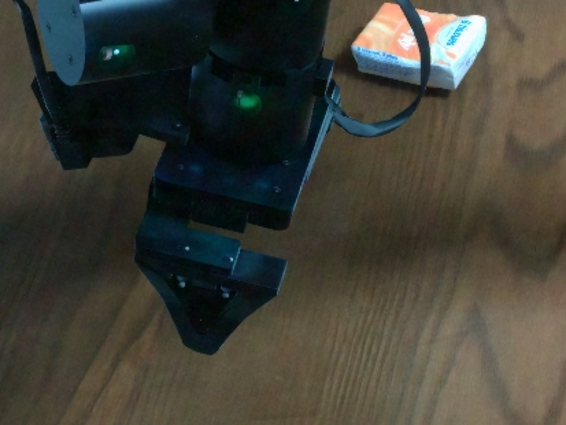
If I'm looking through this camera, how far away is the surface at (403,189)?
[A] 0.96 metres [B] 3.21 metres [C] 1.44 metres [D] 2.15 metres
[C] 1.44 metres
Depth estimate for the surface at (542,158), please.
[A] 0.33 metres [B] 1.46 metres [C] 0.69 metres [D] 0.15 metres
[B] 1.46 metres
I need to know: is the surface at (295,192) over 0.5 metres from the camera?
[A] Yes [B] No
[A] Yes
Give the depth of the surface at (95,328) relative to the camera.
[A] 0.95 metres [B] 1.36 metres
[B] 1.36 metres
